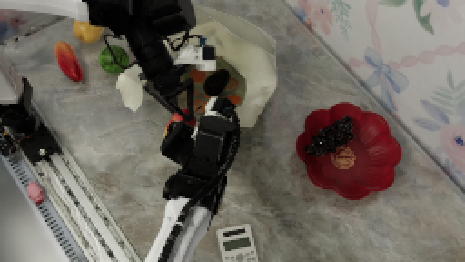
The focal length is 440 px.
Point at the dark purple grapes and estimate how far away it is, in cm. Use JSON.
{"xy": [326, 142], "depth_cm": 99.4}
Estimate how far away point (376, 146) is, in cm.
108.4
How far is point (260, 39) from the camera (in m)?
1.060
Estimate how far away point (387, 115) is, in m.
1.145
